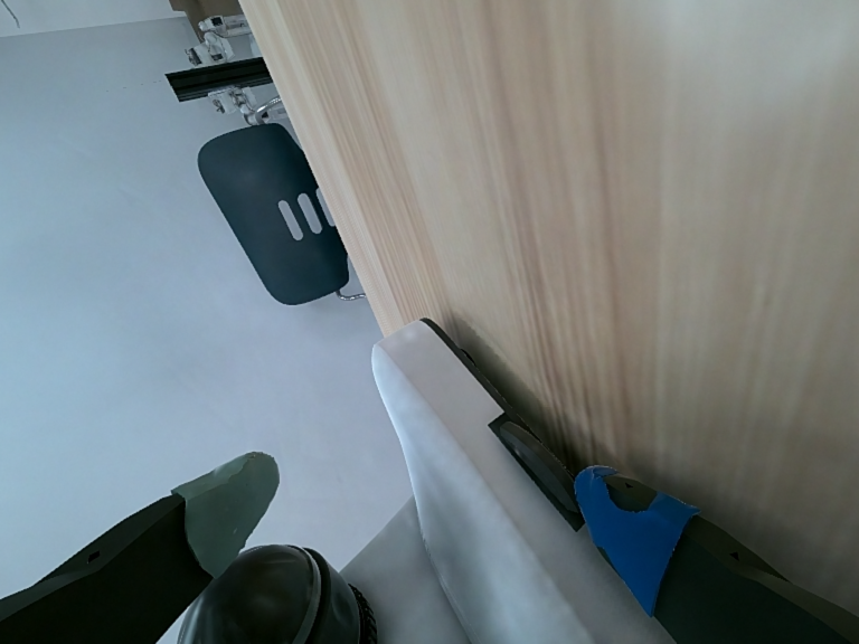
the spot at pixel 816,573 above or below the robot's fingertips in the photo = below
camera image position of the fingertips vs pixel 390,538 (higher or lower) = higher
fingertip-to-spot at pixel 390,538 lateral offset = 18 mm left
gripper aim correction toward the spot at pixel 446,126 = 8 mm right, 105 mm up
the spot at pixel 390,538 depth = 172 mm
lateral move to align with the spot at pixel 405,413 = 8 mm left
